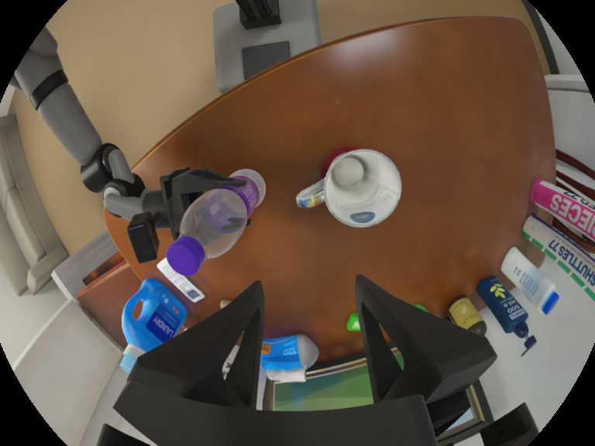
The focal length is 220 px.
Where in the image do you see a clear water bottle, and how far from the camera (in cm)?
(211,210), 18.7 cm

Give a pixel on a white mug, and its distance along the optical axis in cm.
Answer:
[365,179], 33.3 cm

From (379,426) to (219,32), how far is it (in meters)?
1.129

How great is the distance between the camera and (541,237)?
0.289 meters

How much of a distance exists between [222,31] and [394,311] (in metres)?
1.104

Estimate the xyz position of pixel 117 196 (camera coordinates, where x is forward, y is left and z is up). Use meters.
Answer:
(0.230, 0.246, 0.036)

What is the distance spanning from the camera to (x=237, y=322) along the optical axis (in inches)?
2.78

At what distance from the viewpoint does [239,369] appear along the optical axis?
0.266 ft

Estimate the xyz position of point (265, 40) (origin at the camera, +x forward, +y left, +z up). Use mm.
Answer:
(687, 133, 752)

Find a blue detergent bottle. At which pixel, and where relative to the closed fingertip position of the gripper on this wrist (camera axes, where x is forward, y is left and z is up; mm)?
(157,324), offset (286, 326, -198)

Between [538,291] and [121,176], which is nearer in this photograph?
[121,176]

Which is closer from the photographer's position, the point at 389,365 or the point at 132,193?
the point at 389,365

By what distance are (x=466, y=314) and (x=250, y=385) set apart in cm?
54.9

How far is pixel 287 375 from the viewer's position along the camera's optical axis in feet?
1.474

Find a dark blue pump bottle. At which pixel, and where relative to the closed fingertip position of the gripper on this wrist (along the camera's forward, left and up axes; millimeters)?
(504, 313), offset (200, -464, -171)

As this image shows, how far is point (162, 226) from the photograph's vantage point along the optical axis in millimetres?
259

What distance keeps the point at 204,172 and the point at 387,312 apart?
273mm

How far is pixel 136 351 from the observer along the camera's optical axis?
1.038 feet

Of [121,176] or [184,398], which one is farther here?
[121,176]

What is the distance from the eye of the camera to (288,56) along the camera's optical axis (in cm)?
71.3

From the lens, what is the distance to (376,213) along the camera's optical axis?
0.270 metres
